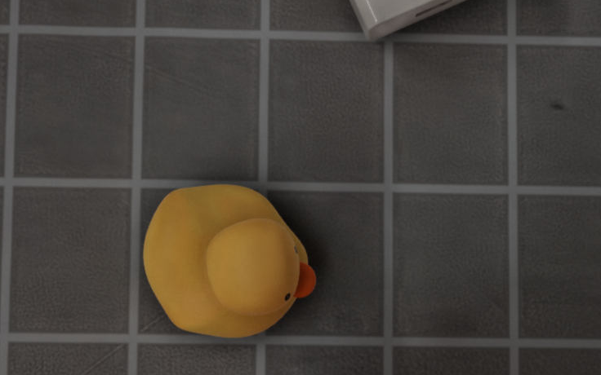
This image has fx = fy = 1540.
How far away from the viewer does the yellow rubber duck near [229, 287] sit? [mm] Number only.
Answer: 432
Please estimate how far the point at [455, 46] lies from the yellow rubber duck near [229, 287]. [mm] Number only.
Answer: 112
What's the depth to the point at [469, 201]? [mm] Number only.
Answer: 478
